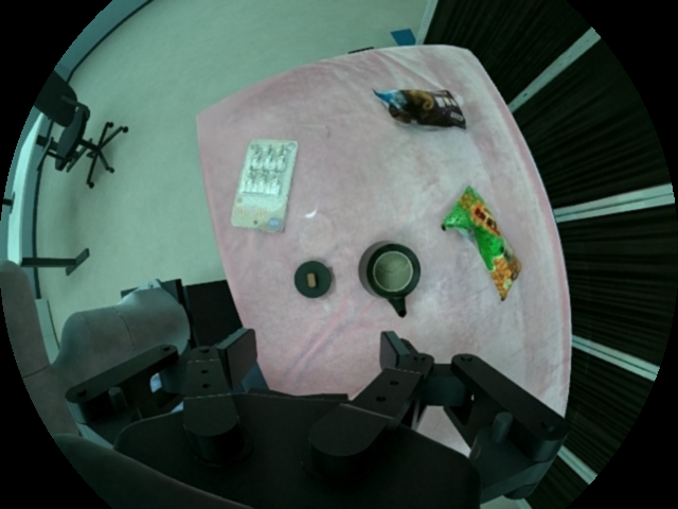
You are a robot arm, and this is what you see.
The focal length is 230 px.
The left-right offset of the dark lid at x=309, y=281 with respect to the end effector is 33 mm left.
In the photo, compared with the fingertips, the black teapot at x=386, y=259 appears higher.
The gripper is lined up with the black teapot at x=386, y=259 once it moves 90 mm right and 48 mm up.
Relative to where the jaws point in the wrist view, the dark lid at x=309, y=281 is 13 mm up.
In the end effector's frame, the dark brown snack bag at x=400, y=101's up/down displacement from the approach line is 334 mm up.
